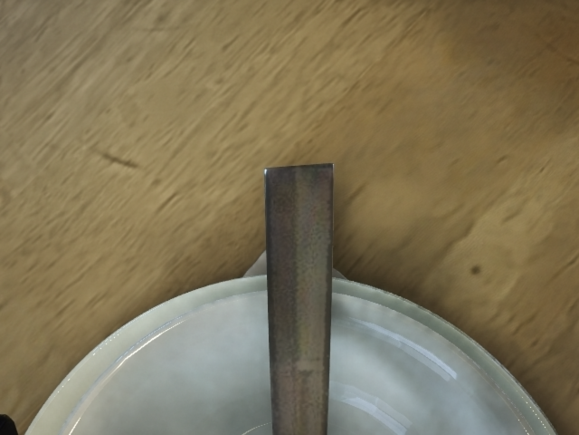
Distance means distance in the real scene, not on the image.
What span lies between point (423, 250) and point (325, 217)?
0.170 ft

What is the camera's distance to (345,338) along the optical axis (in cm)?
18.3

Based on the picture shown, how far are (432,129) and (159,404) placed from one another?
125mm

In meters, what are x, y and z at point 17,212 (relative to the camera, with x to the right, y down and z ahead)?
(-0.100, -0.002, 0.252)

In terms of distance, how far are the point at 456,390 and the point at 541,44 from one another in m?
0.128

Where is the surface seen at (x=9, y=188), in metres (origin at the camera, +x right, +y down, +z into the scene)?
(-0.104, -0.011, 0.255)

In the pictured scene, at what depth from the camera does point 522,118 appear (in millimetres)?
228

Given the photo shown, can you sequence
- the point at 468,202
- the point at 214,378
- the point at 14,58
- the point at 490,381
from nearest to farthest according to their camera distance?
1. the point at 490,381
2. the point at 214,378
3. the point at 468,202
4. the point at 14,58

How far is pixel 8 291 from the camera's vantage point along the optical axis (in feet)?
0.800

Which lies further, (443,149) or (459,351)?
(443,149)

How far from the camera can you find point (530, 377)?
206mm

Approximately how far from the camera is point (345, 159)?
23.5cm

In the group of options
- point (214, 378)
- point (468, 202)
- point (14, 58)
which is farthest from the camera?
point (14, 58)

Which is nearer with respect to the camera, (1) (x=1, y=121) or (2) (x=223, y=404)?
(2) (x=223, y=404)

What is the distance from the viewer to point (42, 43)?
0.887ft

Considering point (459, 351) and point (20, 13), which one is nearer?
point (459, 351)

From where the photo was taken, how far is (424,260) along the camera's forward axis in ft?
0.725

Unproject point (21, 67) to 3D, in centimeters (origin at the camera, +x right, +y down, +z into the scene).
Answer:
(-10.5, -5.9, 26.9)

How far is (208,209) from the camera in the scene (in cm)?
23.9

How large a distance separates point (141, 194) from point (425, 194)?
100mm

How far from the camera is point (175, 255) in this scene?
0.236m

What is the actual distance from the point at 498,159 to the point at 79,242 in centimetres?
14.8

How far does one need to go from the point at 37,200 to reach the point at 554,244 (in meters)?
0.180
